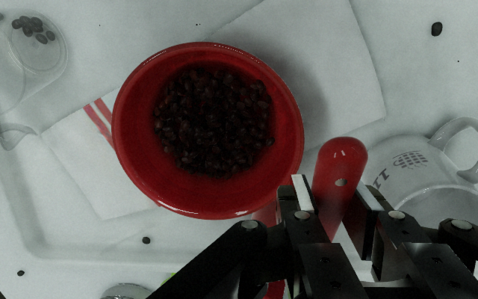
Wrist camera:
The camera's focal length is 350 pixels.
What advance is still needed to bring the fingertips level with the dark beans located at [218, 113]?
Approximately 0.176 m.
how far sideways is the dark beans located at [218, 113] from the tool tip
It comes to 0.062 m left.
